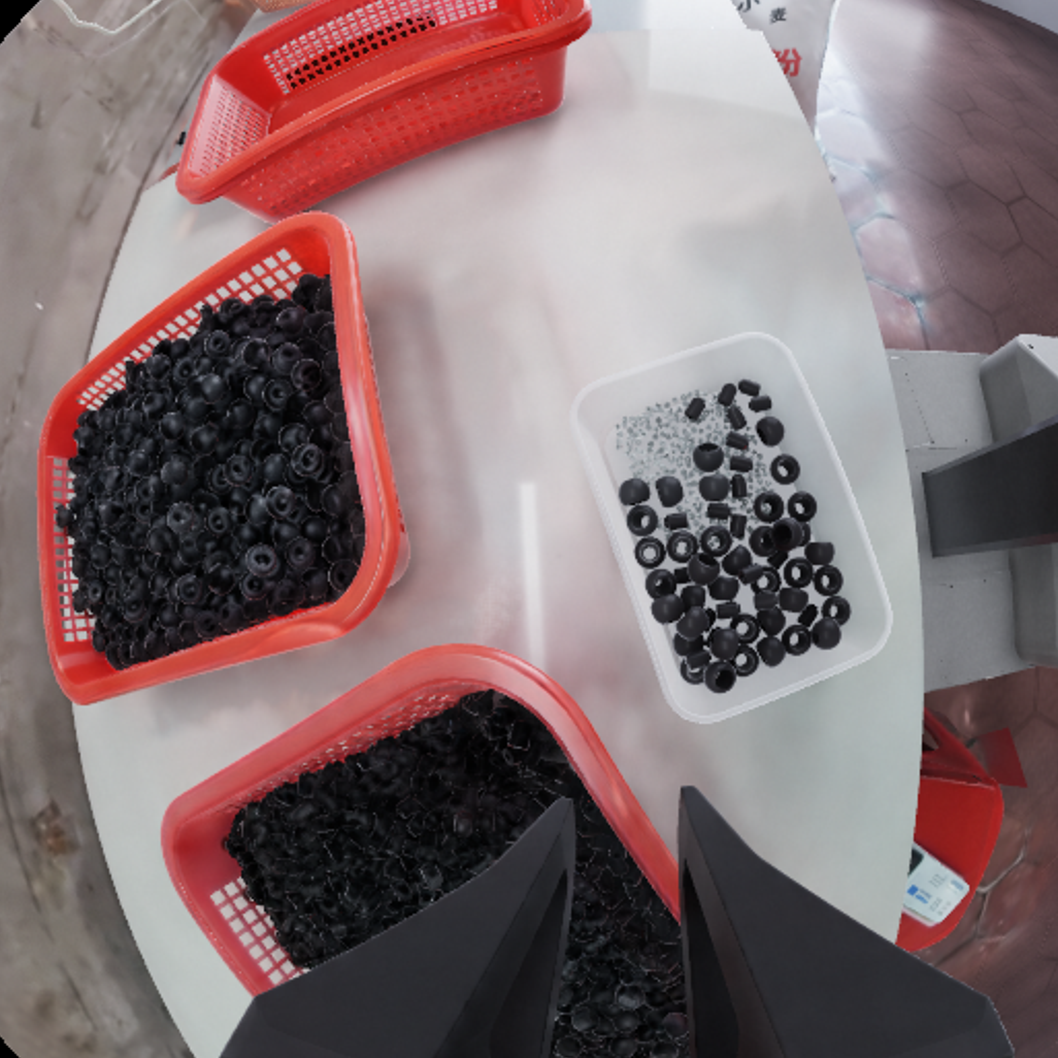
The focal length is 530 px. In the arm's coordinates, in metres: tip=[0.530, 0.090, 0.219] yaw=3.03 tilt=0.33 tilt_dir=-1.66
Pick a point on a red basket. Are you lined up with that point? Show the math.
Red basket: pixel (333, 256)
Where the gripper would land: (635, 668)
Gap right in the picture ≈ -0.156 m
Gap up in the picture ≈ 0.224 m
Picture right, in the arm's axes = (cos(yaw), sin(yaw)) = (cos(3.03), sin(3.03)) = (-0.994, 0.111)
Picture up, in the arm's axes = (-sin(yaw), cos(yaw)) = (-0.111, -0.994)
Move = gap right × picture right + gap up × picture up = -0.156 × (-0.994, 0.111) + 0.224 × (-0.111, -0.994) = (0.130, -0.240) m
Goal = tip + move = (0.530, 0.090) + (0.130, -0.240) = (0.660, -0.150) m
Distance to move = √(0.130² + (-0.240)²) = 0.273 m
Lined up (within 0.02 m)? 0.273 ≥ 0.02, so no
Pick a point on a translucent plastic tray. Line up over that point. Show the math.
Translucent plastic tray: pixel (696, 368)
Where the gripper would land: (635, 668)
Gap right in the picture ≈ 0.036 m
Gap up in the picture ≈ 0.163 m
Picture right, in the arm's axes = (cos(yaw), sin(yaw)) = (cos(3.03), sin(3.03)) = (-0.994, 0.111)
Picture up, in the arm's axes = (-sin(yaw), cos(yaw)) = (-0.111, -0.994)
Move = gap right × picture right + gap up × picture up = 0.036 × (-0.994, 0.111) + 0.163 × (-0.111, -0.994) = (-0.054, -0.158) m
Goal = tip + move = (0.530, 0.090) + (-0.054, -0.158) = (0.476, -0.068) m
Distance to move = √((-0.054)² + (-0.158)²) = 0.167 m
Lined up to begin with (within 0.02 m)? 0.167 ≥ 0.02, so no
